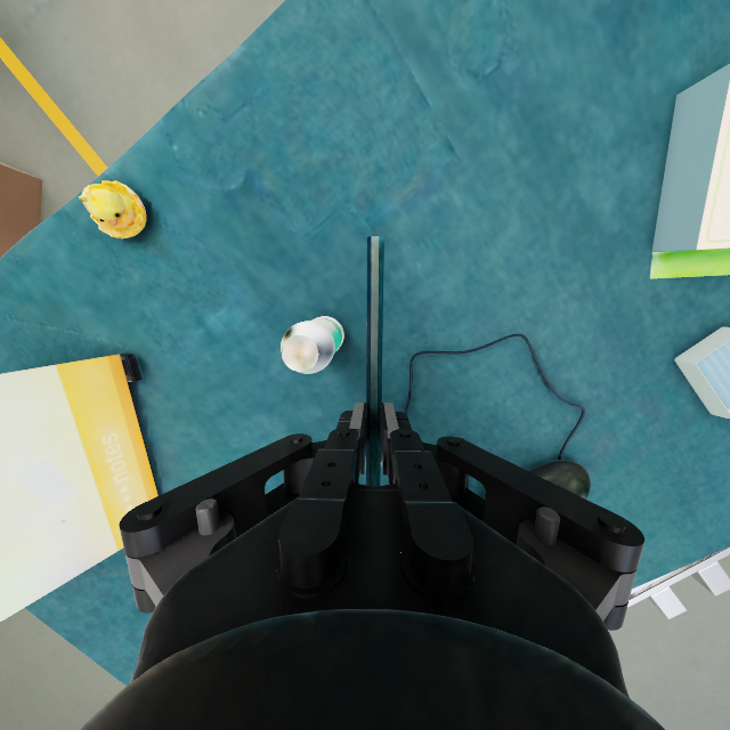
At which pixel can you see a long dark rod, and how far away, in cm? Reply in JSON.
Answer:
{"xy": [373, 321], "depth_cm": 14.1}

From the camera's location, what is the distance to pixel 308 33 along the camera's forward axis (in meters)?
0.238

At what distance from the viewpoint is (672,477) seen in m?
0.317

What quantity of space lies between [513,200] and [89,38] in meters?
1.445

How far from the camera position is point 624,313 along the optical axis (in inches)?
11.01

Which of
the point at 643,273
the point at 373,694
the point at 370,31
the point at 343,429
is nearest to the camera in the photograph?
the point at 373,694

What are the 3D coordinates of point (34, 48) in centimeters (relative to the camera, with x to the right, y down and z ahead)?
(-103.6, -99.3, 87.2)

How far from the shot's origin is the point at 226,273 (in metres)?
0.283

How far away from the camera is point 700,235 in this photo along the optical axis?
0.744 ft

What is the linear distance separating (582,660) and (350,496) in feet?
0.172

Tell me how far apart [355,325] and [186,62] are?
1205 mm

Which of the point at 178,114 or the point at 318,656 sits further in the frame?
the point at 178,114

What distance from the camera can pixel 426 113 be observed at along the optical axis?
0.248m

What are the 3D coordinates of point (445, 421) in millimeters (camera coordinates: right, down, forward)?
(90, 63, 310)

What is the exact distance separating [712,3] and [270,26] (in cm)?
36.3

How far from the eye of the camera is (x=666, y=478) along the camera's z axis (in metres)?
0.317

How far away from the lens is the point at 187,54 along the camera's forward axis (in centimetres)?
86.4

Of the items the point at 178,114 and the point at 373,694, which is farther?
the point at 178,114
